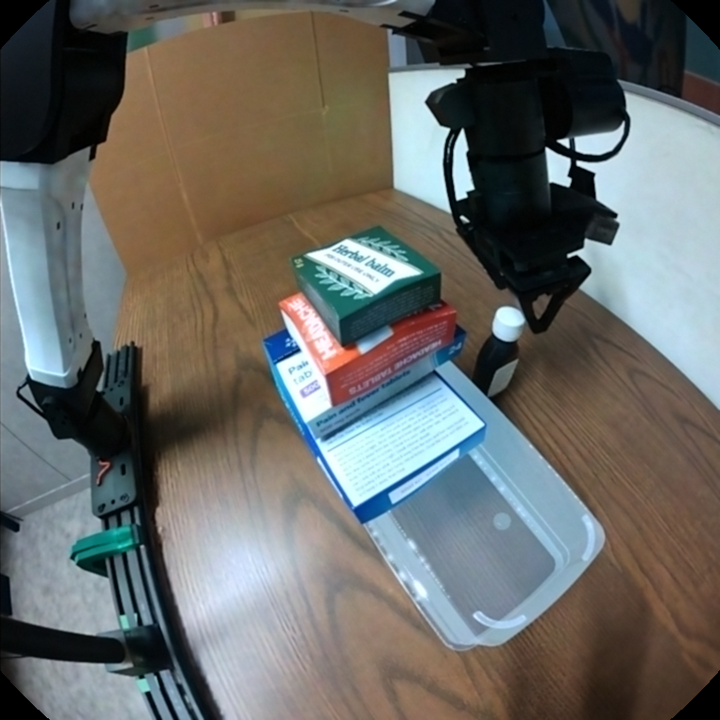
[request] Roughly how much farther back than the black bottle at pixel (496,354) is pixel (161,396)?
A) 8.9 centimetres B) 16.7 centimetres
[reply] A
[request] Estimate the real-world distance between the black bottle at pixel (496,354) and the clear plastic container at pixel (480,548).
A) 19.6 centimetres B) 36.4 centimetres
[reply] A
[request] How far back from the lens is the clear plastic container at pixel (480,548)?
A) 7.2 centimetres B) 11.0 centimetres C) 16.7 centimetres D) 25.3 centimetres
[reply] C
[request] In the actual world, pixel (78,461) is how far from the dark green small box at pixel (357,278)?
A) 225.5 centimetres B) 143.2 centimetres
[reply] B
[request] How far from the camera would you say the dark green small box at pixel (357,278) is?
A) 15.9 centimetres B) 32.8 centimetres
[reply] A
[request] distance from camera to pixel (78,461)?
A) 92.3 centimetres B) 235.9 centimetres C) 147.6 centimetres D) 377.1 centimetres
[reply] A
